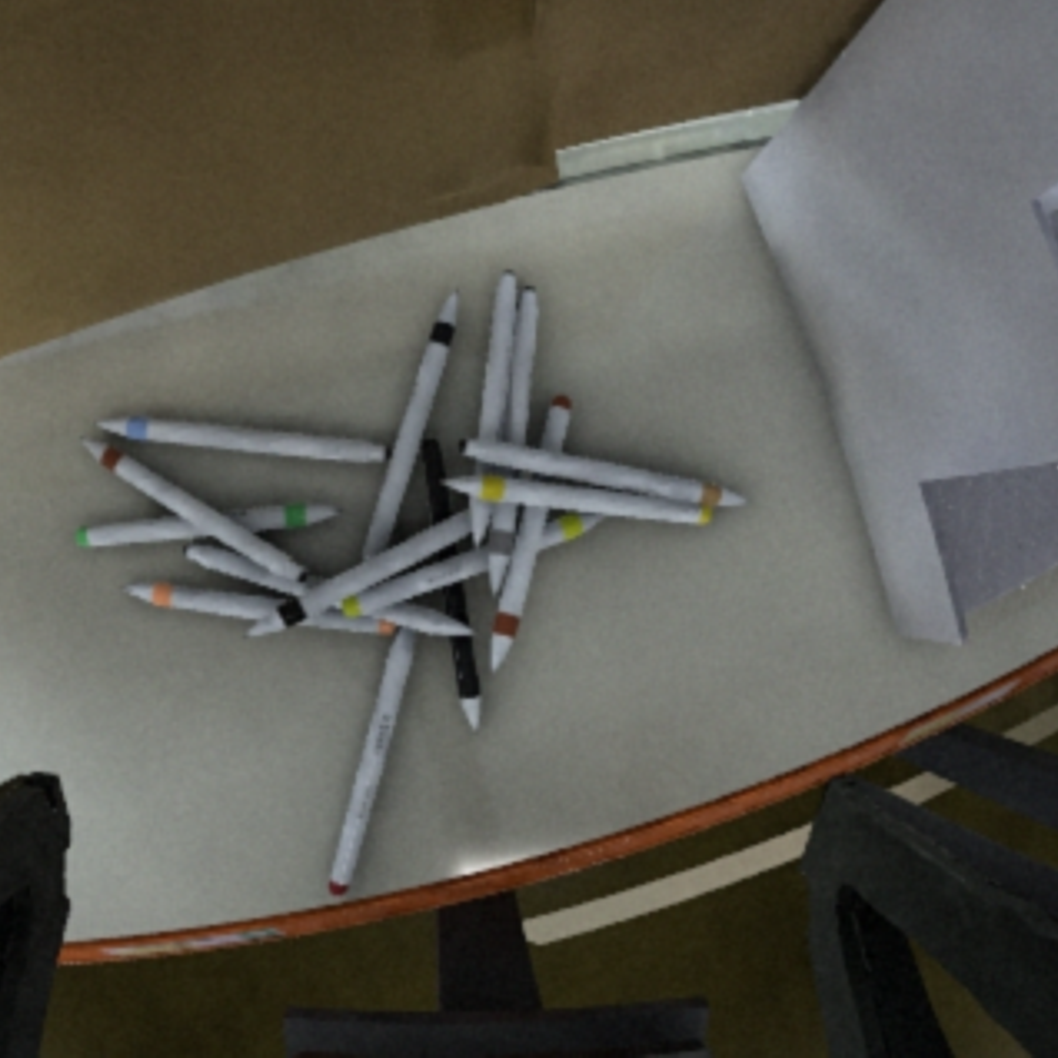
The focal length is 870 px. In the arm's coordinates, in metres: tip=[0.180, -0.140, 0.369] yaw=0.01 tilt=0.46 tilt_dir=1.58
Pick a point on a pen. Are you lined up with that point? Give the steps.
Pen: pixel (660, 484)
Going straight down, the gripper lands at: (431, 611)
Gap right in the image ≈ 0.100 m
Gap up in the image ≈ 0.055 m
Image right, in the arm's axes = (cos(yaw), sin(yaw)) = (cos(0.01), sin(0.01)) = (1.000, 0.010)
Image up, in the arm's axes = (-sin(yaw), cos(yaw)) = (-0.010, 1.000)
Move = gap right · image right + gap up · image up = 0.100 · (1.000, 0.010) + 0.055 · (-0.010, 1.000) = (0.099, 0.056) m
Goal = tip + move = (0.180, -0.140) + (0.099, 0.056) = (0.279, -0.084) m
Length of the move = √(0.099² + 0.056²) = 0.114 m
Lined up (within 0.02 m)? 0.114 ≥ 0.02, so no
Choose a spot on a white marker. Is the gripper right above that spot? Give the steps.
White marker: pixel (207, 603)
Going straight down, the gripper lands at: (431, 611)
Gap right in the image ≈ -0.099 m
Gap up in the image ≈ 0.000 m
Image right, in the arm's axes = (cos(yaw), sin(yaw)) = (cos(0.01), sin(0.01)) = (1.000, 0.010)
Image up, in the arm's axes = (-sin(yaw), cos(yaw)) = (-0.010, 1.000)
Move = gap right · image right + gap up · image up = -0.099 · (1.000, 0.010) + 0.000 · (-0.010, 1.000) = (-0.099, -0.001) m
Goal = tip + move = (0.180, -0.140) + (-0.099, -0.001) = (0.081, -0.141) m
Length of the move = √((-0.099)² + (-0.001)²) = 0.099 m
Lined up (within 0.02 m)? 0.099 ≥ 0.02, so no
